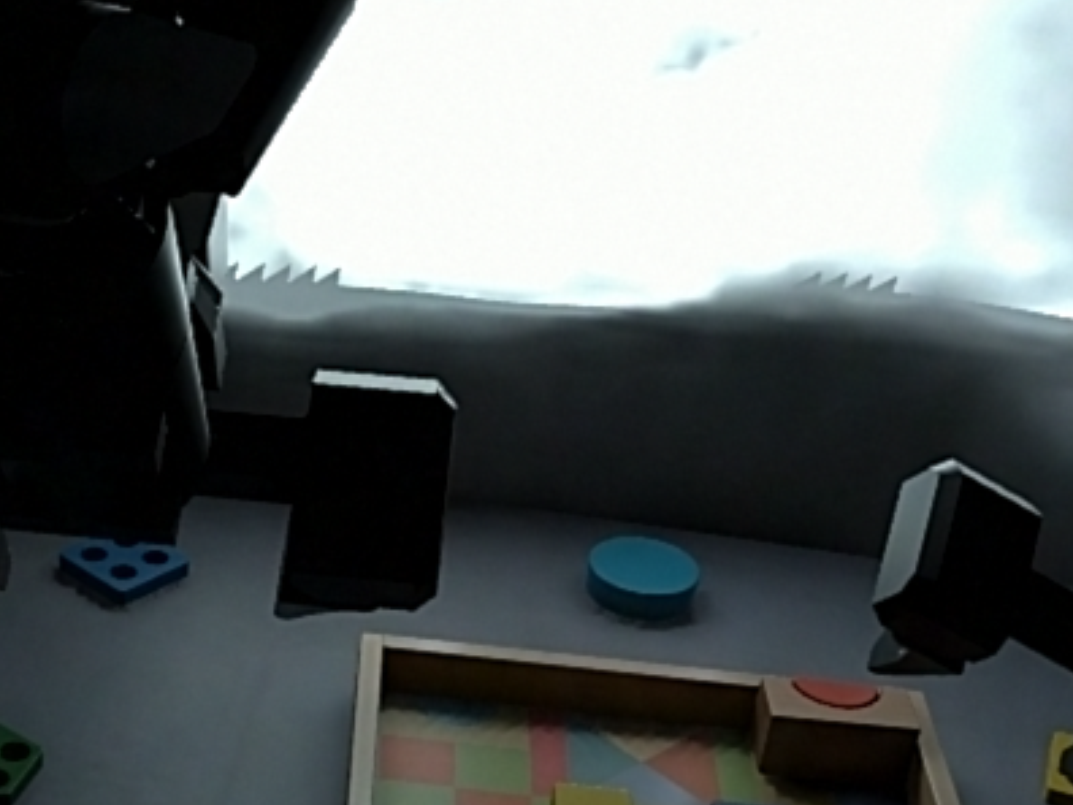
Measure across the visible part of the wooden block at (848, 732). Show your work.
Actual size ~ 6.6 cm
Edges: (750, 723), (918, 739)
Apparent size = sqrt((918 - 750)**2 + (739 - 723)**2) = 169 px
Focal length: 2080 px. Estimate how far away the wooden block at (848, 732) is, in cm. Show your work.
Depth = focal length * actual size / apparent size = 2080 * 6.6 / 169 = 81.2 cm
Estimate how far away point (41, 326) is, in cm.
44.8
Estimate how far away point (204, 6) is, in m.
0.480
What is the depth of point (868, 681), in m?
0.918
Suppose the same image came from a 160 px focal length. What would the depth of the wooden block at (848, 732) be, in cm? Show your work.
Depth = focal length * actual size / apparent size = 160 * 6.6 / 169 = 6.2 cm
